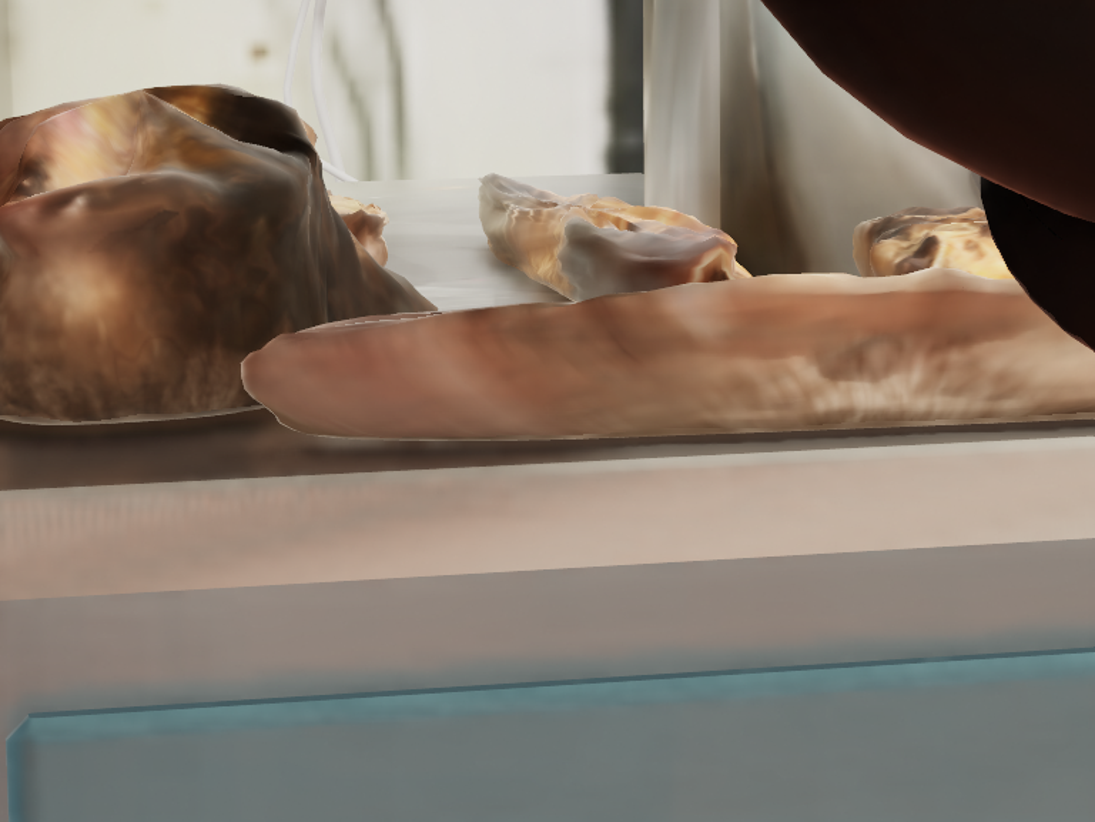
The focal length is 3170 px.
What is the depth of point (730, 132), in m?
1.119
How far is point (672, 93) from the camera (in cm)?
121.6
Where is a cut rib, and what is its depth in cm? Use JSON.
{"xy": [625, 344], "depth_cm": 79.5}
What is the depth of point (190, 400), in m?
0.831
